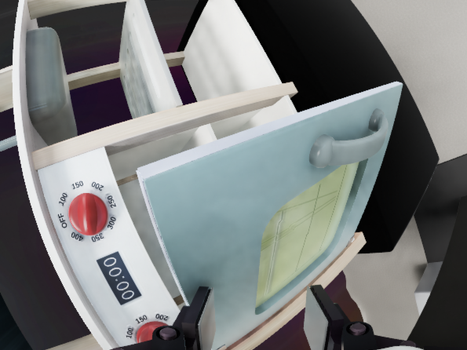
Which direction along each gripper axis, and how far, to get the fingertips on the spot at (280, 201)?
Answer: right 11 mm, up 62 mm, forward 7 mm
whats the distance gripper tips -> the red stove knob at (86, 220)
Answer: 156 mm
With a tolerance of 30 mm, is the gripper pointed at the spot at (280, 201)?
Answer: no
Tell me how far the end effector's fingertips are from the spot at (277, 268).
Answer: 87 mm
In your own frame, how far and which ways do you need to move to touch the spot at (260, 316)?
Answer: right 5 mm, down 76 mm, forward 109 mm
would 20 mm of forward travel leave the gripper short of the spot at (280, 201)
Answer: no
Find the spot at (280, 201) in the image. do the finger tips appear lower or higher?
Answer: lower
